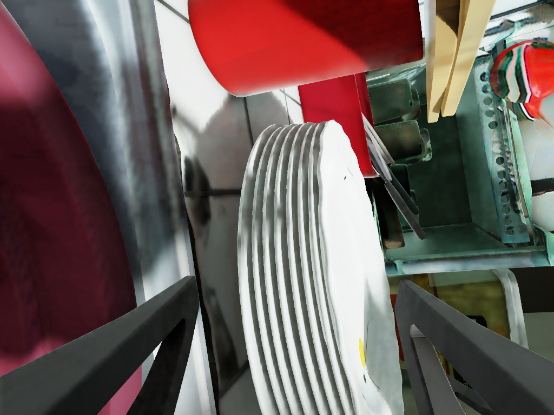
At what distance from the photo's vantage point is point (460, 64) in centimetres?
13.3

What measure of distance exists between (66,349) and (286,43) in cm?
17.9

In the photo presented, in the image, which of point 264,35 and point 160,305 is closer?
point 160,305

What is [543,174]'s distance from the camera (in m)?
0.470

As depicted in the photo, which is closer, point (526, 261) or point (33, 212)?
point (33, 212)

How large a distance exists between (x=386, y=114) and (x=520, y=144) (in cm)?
20.0

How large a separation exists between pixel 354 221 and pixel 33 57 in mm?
268

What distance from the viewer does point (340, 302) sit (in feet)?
0.687

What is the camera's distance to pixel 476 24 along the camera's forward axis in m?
0.103

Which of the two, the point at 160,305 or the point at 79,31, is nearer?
the point at 160,305

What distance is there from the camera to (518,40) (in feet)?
1.541

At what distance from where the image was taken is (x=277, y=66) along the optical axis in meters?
0.203

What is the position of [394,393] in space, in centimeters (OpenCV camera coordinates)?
(9.4, 14.8, 26.2)

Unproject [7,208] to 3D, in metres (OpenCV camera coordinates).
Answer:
(-0.095, 0.000, 0.116)

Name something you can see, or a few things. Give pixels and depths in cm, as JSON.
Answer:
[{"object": "yellow flat lids", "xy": [447, 49], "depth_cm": 11.9}]

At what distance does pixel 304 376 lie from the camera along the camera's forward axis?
149 mm

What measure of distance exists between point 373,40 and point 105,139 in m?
0.144

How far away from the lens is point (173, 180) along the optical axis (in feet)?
0.522
